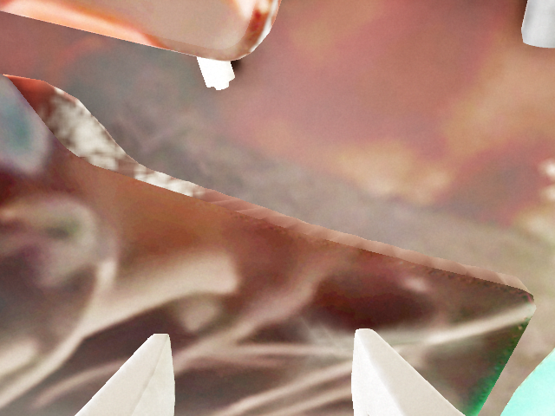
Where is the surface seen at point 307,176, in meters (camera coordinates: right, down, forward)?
(0.010, -0.011, 0.217)

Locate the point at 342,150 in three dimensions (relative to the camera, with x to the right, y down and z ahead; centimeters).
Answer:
(2.1, -1.9, 21.1)

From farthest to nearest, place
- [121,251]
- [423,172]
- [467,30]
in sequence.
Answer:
[423,172] → [467,30] → [121,251]

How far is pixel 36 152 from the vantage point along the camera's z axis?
14.6 centimetres

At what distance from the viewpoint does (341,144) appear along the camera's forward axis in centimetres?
21.1

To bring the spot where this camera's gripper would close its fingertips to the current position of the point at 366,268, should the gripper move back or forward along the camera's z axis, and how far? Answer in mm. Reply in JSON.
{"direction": "forward", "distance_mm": 43}

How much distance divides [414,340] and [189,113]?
0.102 m

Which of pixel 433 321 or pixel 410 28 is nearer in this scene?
pixel 433 321

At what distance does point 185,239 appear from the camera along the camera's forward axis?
157 millimetres

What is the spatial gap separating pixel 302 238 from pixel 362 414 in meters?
0.057

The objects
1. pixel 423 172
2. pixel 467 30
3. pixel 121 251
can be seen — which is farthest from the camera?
pixel 423 172

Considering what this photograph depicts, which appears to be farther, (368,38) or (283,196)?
(283,196)

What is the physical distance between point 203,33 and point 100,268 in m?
0.062

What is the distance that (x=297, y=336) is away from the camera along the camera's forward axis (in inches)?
6.77

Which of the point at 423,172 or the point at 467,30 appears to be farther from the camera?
the point at 423,172

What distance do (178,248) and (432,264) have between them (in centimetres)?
6.3

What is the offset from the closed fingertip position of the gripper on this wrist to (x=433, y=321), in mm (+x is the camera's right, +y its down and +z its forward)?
(42, 2, 49)

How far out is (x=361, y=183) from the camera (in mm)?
215

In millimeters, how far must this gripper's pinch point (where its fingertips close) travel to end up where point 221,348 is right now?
58

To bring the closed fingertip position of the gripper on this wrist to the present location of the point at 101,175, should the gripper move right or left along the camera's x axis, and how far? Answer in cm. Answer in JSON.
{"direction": "left", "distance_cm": 3.8}

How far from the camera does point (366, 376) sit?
103 mm

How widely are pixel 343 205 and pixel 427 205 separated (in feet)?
0.090

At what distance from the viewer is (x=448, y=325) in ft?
0.550

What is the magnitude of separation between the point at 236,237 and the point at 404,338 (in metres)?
0.052

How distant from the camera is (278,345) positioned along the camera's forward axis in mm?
173

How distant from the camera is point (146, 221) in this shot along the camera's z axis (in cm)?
15.4

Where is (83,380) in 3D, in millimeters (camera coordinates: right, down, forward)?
(-52, 46, 174)
